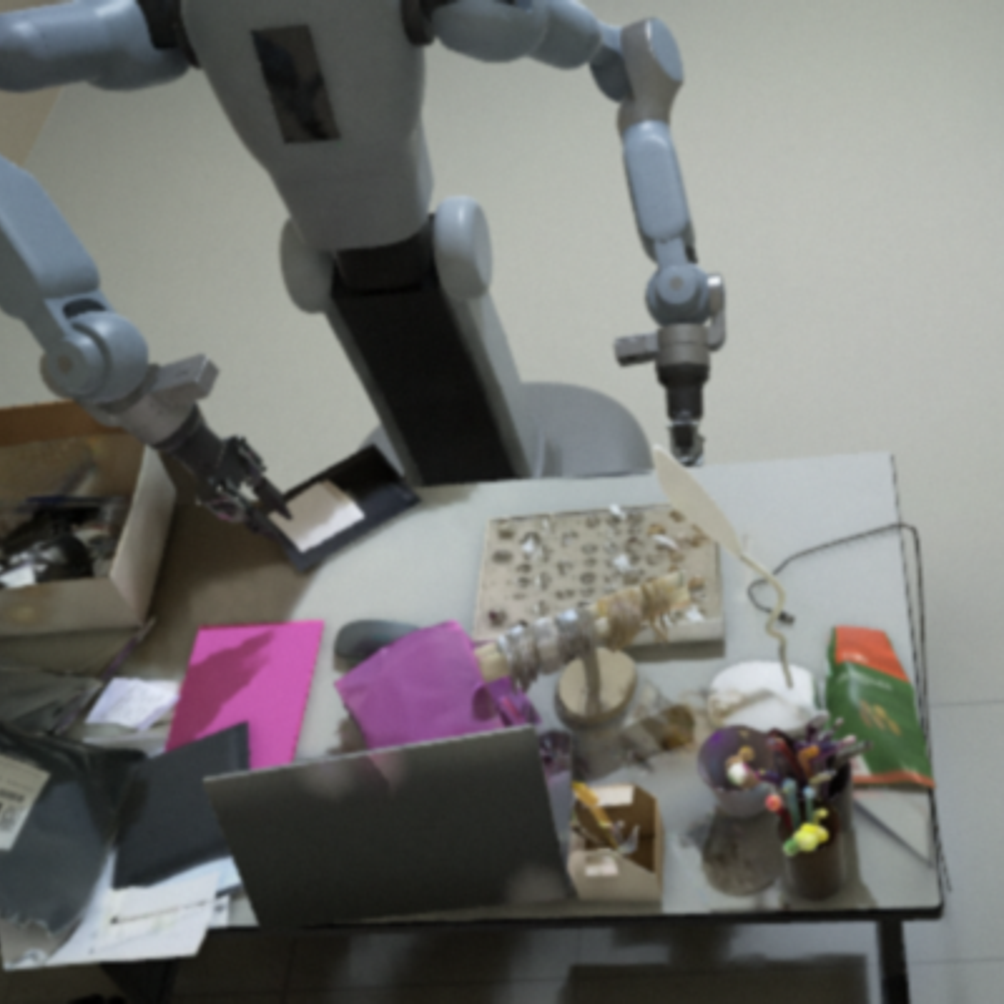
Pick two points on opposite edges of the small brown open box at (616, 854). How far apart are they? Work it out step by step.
Actual size: about 12.1 cm
Edge pixels: (616, 783), (616, 901)
Apparent size = 901 - 783 = 118 px
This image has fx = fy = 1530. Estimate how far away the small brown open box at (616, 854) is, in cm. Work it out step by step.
Distance = focal length * actual size / apparent size = 1530 * 12.1 / 118 = 156.9 cm
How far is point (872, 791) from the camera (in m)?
1.59
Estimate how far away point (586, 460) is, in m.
2.64
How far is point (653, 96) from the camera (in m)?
2.10
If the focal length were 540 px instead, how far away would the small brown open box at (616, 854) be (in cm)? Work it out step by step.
Distance = focal length * actual size / apparent size = 540 * 12.1 / 118 = 55.4 cm
